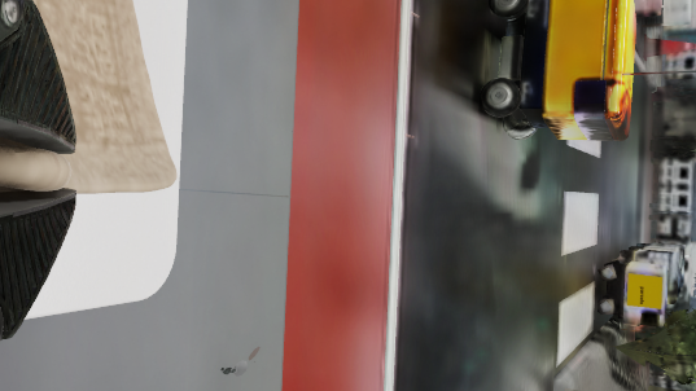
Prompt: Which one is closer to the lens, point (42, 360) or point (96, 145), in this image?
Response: Point (96, 145).

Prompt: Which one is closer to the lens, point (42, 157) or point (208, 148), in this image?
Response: Point (42, 157).

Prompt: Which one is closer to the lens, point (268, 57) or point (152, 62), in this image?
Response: Point (152, 62).

